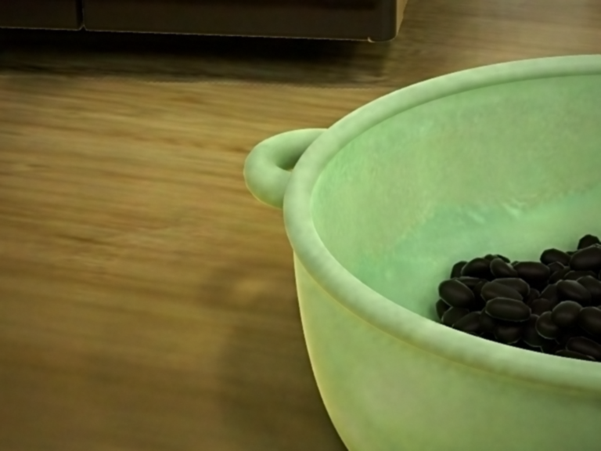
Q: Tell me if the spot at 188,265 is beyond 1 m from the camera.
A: no
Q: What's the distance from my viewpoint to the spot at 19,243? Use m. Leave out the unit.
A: 0.478
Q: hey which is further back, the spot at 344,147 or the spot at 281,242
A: spot at 281,242
